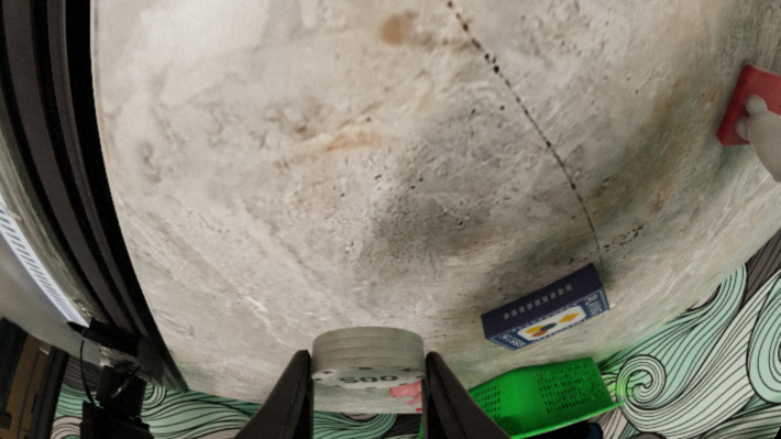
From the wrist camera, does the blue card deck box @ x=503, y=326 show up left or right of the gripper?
The answer is right.

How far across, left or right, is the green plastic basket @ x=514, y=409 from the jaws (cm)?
Best guess: 19.2 cm to the right.

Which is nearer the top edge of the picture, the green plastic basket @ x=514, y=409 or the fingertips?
The fingertips are nearer the top of the picture than the green plastic basket @ x=514, y=409.

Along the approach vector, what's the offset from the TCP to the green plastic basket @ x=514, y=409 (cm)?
9.4 cm in the pointing direction.

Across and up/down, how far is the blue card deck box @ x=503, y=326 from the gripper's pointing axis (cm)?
Shift 9.7 cm to the right and 6.9 cm down.

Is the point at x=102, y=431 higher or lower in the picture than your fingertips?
In the picture, the point at x=102, y=431 appears lower than the fingertips.

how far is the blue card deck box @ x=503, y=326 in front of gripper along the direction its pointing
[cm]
Close to 7.0 cm.

